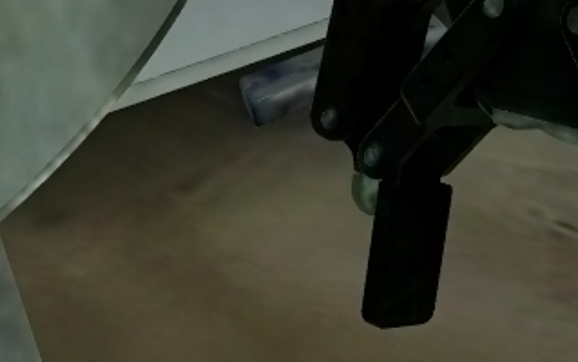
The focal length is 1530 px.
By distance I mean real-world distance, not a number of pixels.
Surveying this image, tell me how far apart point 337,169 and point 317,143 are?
0.08 metres

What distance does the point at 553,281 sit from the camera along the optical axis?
1401mm

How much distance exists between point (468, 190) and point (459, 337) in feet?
0.97

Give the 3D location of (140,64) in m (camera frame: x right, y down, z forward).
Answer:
(-0.045, -0.036, 0.469)

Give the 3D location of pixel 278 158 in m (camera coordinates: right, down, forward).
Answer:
(-0.013, -0.026, 1.768)

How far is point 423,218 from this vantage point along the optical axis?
39.4cm

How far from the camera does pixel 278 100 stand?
73.44 inches

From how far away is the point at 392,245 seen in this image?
38.9 centimetres

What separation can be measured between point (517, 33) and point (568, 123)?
26 millimetres

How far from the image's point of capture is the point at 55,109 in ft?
1.49

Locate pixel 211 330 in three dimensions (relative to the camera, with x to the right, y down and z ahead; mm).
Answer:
(-73, 139, 1427)

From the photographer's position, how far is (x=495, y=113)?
360mm

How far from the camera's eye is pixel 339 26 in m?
0.40

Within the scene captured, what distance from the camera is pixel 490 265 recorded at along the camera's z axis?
1449 millimetres

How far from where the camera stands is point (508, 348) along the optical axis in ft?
4.30
